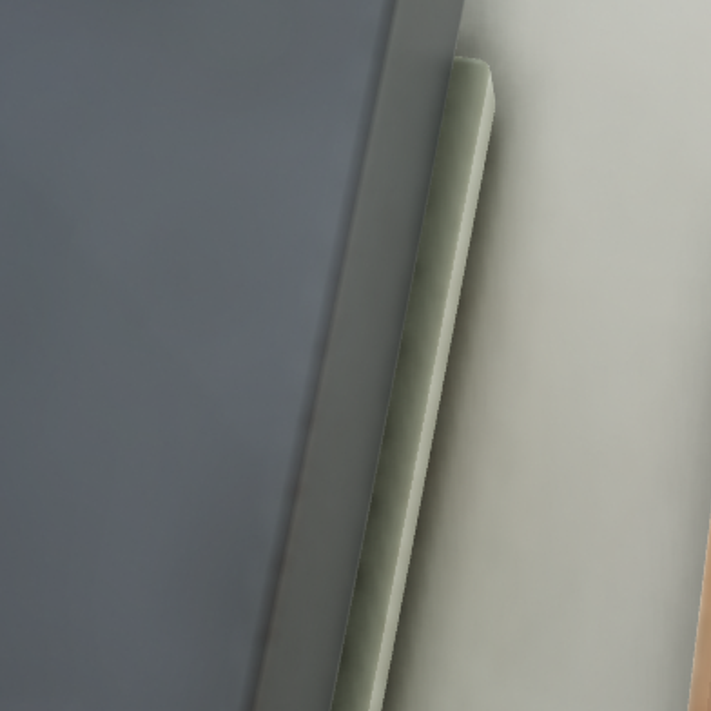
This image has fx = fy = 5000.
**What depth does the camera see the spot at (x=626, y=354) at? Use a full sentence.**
The spot at (x=626, y=354) has a depth from the camera of 57.2 cm.

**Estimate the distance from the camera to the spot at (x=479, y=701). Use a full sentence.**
The spot at (x=479, y=701) has a depth from the camera of 55.9 cm.

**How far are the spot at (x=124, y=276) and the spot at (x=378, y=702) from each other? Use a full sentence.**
The real-world distance between the spot at (x=124, y=276) and the spot at (x=378, y=702) is approximately 5.9 cm.

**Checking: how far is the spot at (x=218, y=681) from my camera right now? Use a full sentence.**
Along the camera's viewing axis, the spot at (x=218, y=681) is 51.3 cm out.

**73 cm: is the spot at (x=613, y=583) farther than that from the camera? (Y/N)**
N

